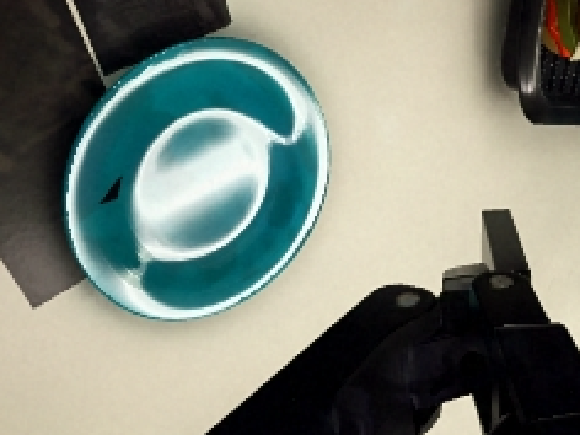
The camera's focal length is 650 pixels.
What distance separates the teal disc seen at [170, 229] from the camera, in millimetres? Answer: ~251 millimetres
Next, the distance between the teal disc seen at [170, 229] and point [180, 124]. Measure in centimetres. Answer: ~3.9 centimetres
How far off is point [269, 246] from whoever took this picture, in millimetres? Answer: ~276 millimetres
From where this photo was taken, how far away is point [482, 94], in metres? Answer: ~0.362 metres
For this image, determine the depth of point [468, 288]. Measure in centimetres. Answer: ~13.0 centimetres
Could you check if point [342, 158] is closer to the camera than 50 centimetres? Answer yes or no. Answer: yes
